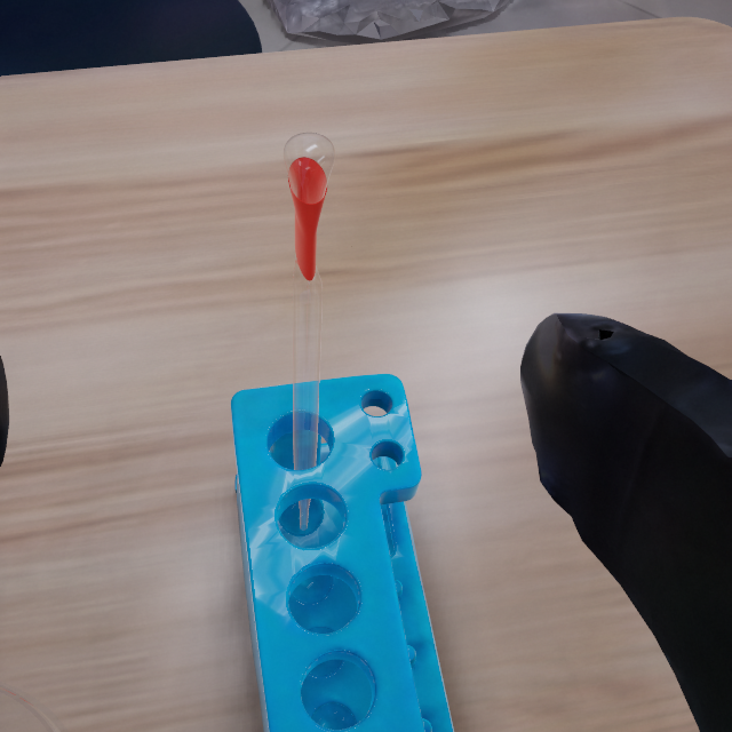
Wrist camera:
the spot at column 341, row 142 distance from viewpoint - 395 mm.
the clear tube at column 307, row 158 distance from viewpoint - 160 mm.
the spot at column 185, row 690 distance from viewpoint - 268 mm.
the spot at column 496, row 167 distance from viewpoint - 391 mm.
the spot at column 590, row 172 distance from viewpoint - 393 mm.
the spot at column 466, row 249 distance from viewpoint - 365 mm.
